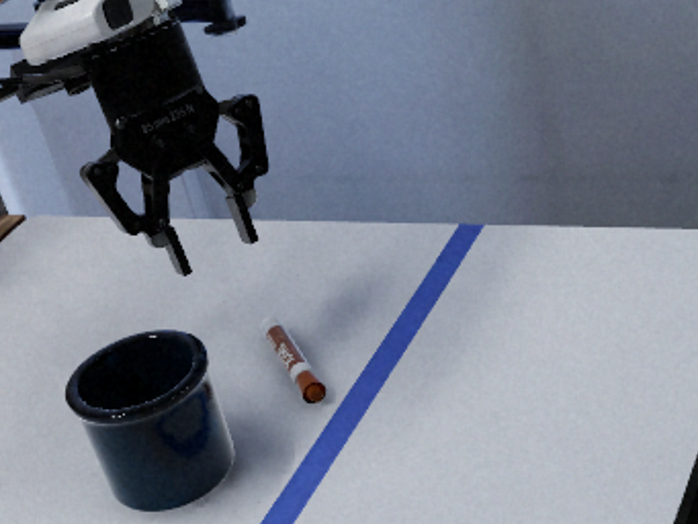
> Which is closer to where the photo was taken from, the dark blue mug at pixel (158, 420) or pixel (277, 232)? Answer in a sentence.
Between the dark blue mug at pixel (158, 420) and pixel (277, 232), the one closer to the camera is the dark blue mug at pixel (158, 420).
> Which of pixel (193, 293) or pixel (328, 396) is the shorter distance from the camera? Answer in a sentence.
In this photo, of pixel (193, 293) and pixel (328, 396), the one closer to the camera is pixel (328, 396).
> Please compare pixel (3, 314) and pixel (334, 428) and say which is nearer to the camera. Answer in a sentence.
Looking at pixel (3, 314) and pixel (334, 428), what sits nearer the lens is pixel (334, 428).
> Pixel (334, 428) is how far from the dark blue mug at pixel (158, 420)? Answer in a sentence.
The straight-line distance between the dark blue mug at pixel (158, 420) and pixel (334, 428) is 5.7in.
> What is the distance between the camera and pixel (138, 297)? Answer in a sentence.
The distance between the lens and pixel (138, 297) is 45.5in.
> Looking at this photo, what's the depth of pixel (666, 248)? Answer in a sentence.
The camera sees pixel (666, 248) at a depth of 40.9in.
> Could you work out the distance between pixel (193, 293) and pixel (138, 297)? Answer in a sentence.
The straight-line distance between pixel (193, 293) and pixel (138, 297) is 2.2in.
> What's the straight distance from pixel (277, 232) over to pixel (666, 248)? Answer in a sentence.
Taking depth into account, pixel (277, 232) and pixel (666, 248) are 14.2in apart.
